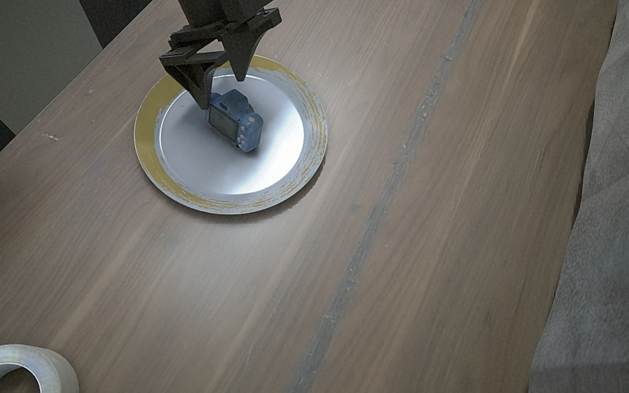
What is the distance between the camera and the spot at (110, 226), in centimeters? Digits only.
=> 52.6
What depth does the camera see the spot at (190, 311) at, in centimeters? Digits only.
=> 49.4
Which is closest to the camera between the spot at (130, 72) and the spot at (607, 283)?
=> spot at (607, 283)
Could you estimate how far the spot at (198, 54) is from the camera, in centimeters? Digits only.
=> 48.8
